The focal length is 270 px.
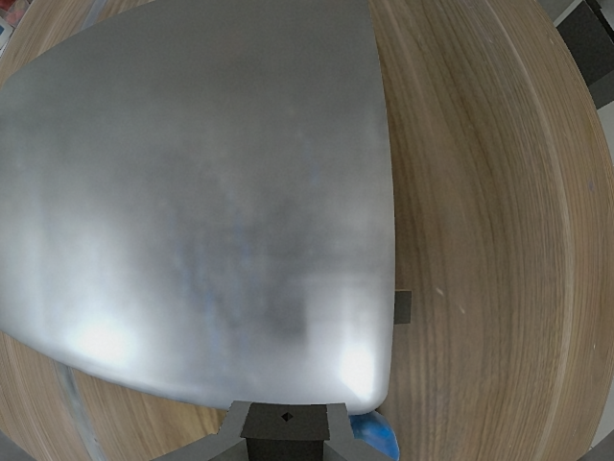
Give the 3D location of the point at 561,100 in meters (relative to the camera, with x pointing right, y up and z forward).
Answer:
(0.206, 0.105, 0.131)

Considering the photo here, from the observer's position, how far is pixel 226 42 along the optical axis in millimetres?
109

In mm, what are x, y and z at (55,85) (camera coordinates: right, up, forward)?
(-178, 102, 112)

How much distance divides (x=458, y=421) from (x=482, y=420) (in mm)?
20

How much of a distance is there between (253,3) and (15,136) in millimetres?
199

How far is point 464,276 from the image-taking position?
0.12 m

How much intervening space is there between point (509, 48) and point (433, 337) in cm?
21.7

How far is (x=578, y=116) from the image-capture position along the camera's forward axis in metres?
0.13

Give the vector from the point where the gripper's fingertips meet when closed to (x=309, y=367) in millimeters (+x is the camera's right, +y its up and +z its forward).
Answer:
(5, 0, 33)

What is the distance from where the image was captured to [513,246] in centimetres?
12.2

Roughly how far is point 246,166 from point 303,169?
0.02 meters

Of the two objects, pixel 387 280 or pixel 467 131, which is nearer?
pixel 387 280

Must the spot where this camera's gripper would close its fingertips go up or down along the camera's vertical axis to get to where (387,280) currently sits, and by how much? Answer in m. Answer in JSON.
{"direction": "up", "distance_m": 0.033}

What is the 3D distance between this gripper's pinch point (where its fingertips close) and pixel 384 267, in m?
0.06

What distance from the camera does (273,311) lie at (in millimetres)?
97

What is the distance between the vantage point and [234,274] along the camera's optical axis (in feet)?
0.32

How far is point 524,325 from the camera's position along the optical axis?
0.387ft

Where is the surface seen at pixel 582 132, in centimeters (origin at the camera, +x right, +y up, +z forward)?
(22.7, 8.1, 12.9)

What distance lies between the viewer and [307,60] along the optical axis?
10.7 centimetres

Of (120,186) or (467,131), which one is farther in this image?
(467,131)

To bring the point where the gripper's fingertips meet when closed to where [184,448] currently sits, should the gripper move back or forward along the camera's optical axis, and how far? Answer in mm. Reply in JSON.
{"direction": "back", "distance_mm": 26}

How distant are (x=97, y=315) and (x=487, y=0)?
1.183 feet

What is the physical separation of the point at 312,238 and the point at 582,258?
0.20m

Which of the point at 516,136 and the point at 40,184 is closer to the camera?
the point at 40,184

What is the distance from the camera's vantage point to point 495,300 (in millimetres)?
120
